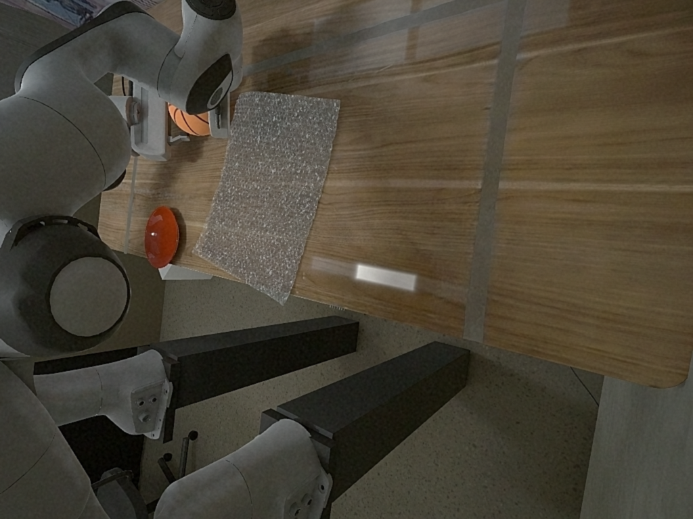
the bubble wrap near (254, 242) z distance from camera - 75.6 centimetres
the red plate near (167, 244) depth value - 95.0 centimetres
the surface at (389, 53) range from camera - 59.2 centimetres
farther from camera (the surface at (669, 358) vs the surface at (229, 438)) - The surface at (229, 438)
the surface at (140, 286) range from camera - 243.2 centimetres
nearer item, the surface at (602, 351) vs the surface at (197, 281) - The surface at (602, 351)
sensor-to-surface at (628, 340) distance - 40.2 centimetres
